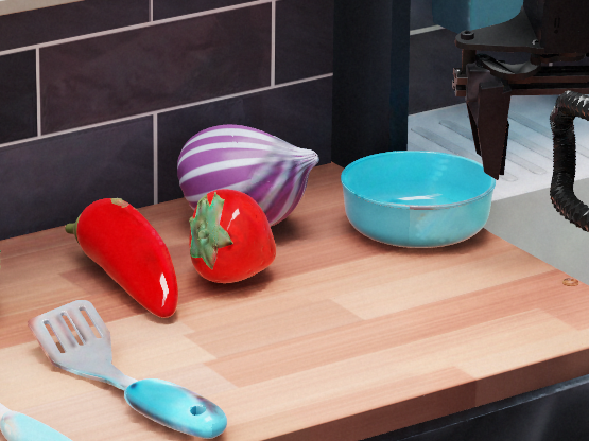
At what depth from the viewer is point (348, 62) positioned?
148.9 centimetres

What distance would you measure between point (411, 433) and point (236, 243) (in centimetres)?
13.1

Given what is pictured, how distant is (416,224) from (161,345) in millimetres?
155

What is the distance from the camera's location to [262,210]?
1.406 m

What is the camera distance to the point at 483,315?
1.345 metres

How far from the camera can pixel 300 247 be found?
4.641 ft

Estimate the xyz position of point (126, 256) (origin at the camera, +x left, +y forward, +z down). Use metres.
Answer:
(0.075, 1.349, 0.016)

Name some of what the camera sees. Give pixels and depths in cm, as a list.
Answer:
- spatula (194,415): 122.5 cm
- red chili pepper (111,225): 136.5 cm
- blue bowl (454,187): 146.0 cm
- red strawberry (232,233): 134.8 cm

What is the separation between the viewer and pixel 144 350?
51.37 inches

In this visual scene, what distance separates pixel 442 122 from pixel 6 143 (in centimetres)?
27.1

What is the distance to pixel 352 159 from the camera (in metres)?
1.502

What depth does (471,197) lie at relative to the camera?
145.3cm

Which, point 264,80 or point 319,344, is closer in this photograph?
point 319,344

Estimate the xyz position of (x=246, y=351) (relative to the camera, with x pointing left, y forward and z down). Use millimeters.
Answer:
(21, 1305, 57)

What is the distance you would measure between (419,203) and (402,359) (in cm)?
17.7

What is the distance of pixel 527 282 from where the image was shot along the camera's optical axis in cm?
138.0

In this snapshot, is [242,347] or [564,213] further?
[242,347]

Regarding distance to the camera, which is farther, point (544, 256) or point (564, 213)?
point (544, 256)
